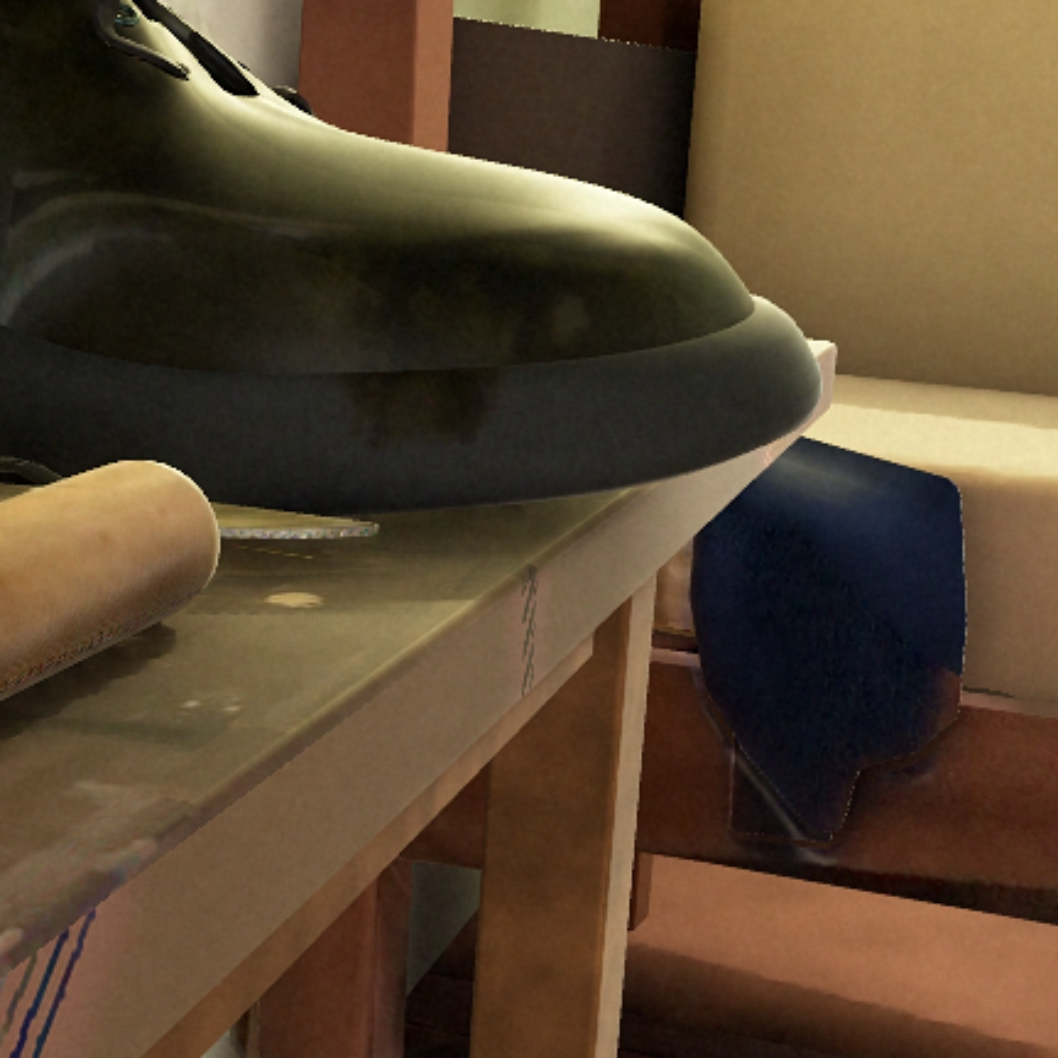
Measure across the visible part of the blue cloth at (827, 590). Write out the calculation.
Real span ≈ 23.3 cm
Opposite edges: (827, 443), (827, 841)
Span in the image = 841 − 443 = 398 px
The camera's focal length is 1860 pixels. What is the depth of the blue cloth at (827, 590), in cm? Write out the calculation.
Distance = focal length × real span / span in the image = 1860 × 23.3 / 398 = 108.9 cm
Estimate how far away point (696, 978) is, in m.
1.711
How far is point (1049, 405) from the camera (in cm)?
136.4
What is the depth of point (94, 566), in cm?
20.3
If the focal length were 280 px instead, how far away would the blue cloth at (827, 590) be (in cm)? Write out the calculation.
Distance = focal length × real span / span in the image = 280 × 23.3 / 398 = 16.4 cm
